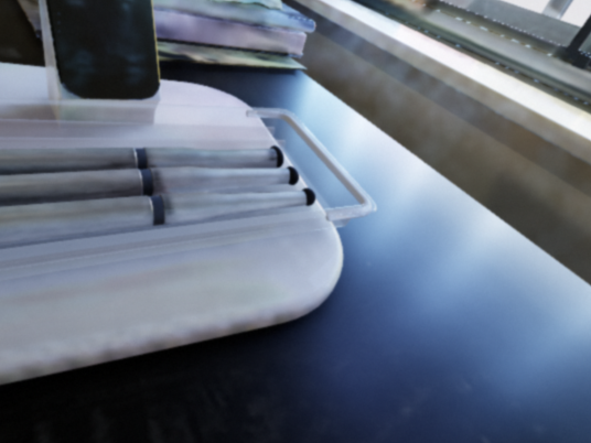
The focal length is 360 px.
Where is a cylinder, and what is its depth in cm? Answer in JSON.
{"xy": [42, 228], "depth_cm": 10.1}
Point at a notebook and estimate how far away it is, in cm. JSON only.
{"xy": [248, 33], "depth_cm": 31.2}
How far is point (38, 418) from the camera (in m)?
0.08
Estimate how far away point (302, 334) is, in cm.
12.3
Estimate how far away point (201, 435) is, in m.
0.09
